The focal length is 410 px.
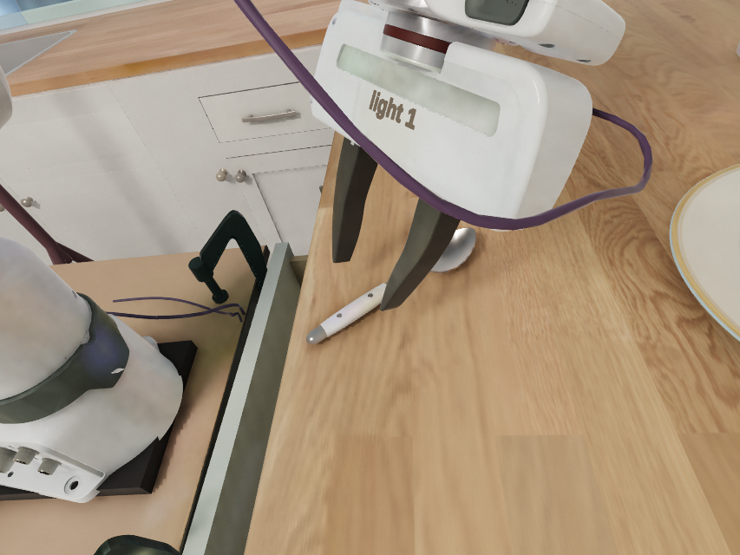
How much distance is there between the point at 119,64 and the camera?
3.171 ft

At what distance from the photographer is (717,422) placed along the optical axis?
240 millimetres

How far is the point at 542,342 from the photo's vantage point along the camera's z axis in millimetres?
294

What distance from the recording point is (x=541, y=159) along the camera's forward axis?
18.4cm

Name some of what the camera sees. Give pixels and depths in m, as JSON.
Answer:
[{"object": "cabinet drawer", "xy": [254, 107], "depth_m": 0.999}, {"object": "spoon", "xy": [375, 297], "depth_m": 0.330}]

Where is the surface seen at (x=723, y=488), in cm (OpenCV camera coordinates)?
(18.5, 11.1, 21.9)

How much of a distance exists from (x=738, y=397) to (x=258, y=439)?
1.269 feet

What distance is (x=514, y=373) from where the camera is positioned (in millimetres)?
281

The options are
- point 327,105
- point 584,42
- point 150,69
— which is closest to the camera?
point 327,105

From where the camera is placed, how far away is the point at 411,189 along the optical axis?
0.374 feet

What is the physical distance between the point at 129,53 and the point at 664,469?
1277 millimetres

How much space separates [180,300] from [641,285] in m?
0.540

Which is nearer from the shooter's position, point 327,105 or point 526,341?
point 327,105

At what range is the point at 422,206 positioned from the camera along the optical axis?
0.247 metres

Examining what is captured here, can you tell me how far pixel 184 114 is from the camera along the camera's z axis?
102.1 centimetres

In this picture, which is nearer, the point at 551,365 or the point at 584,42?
the point at 584,42

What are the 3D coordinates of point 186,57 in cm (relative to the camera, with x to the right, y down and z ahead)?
(-41.8, -50.1, 94.2)

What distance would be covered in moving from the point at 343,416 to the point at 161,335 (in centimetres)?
37.3
